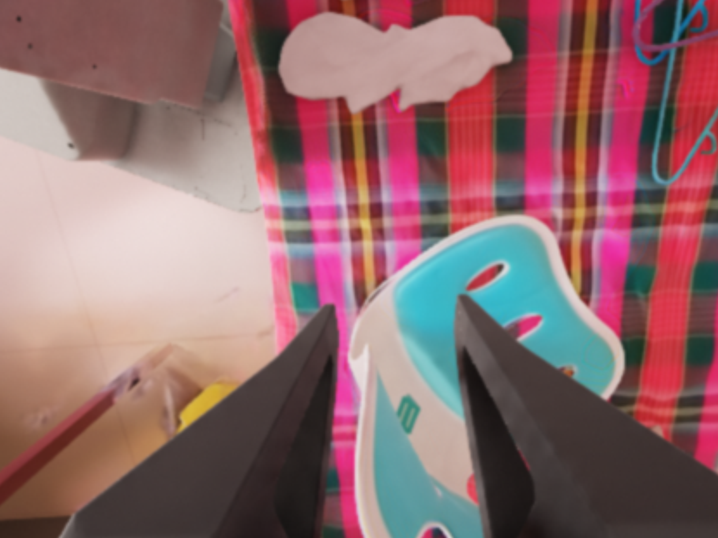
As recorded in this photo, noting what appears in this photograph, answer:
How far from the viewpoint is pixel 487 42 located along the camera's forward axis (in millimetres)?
456

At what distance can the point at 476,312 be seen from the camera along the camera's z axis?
95 millimetres

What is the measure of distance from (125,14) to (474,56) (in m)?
0.380

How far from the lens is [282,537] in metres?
0.067

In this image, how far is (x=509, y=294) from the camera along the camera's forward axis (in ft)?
1.753

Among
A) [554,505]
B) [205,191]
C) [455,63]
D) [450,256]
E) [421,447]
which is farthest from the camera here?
[205,191]

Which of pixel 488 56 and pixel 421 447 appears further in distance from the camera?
pixel 421 447

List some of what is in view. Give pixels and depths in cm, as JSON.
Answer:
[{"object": "blue hanger", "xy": [705, 14], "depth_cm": 43.4}]

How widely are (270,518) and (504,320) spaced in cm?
53.4

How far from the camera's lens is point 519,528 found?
0.082 meters

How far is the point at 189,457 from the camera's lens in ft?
0.187

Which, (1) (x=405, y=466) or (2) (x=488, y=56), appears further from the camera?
(2) (x=488, y=56)

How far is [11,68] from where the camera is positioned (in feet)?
1.170

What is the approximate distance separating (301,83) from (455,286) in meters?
0.318

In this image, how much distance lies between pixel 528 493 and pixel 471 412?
0.069 ft

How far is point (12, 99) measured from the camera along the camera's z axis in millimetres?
665

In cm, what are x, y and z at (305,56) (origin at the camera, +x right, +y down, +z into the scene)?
(-6.0, -24.7, 47.9)

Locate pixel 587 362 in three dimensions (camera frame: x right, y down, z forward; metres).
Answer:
(0.332, 0.136, 0.546)
